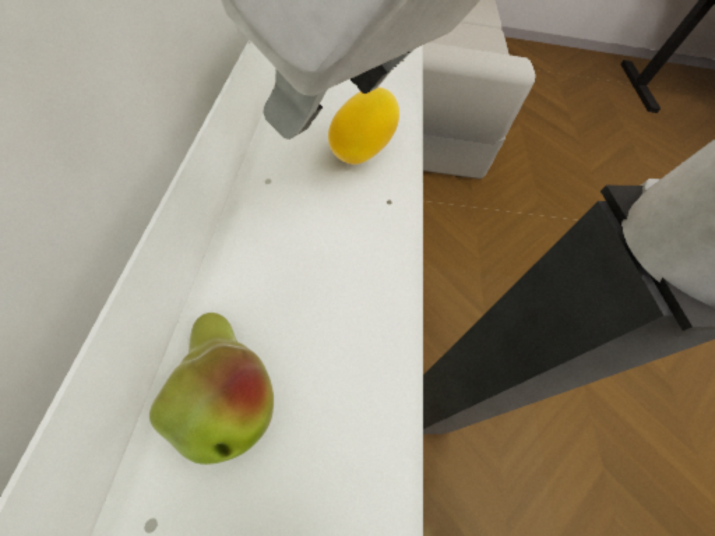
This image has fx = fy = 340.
Query: Quick one: depth of the yellow fruit at pixel [359, 126] (centimeters)? Answer in JSON.
Result: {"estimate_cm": 32.9}
Query: Which is the far one, point [126, 447] or point [408, 310]? Answer in JSON.
Result: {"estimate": "point [408, 310]"}
Query: I want to know how far point [203, 390] is from the camera. In centimeters, please. Answer in JSON.
Result: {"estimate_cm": 18.3}
Query: Estimate the distance from the camera to point [28, 384]. In centimeters, please. Answer in JSON.
Result: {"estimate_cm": 21.9}
Query: distance camera point [521, 459]
In centimeters, please. Answer in JSON.
Result: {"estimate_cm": 119.7}
Query: Tell me how far into the scene point [637, 231] sits, measured from the camera. In centimeters, please. Answer in JSON.
Result: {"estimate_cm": 34.4}
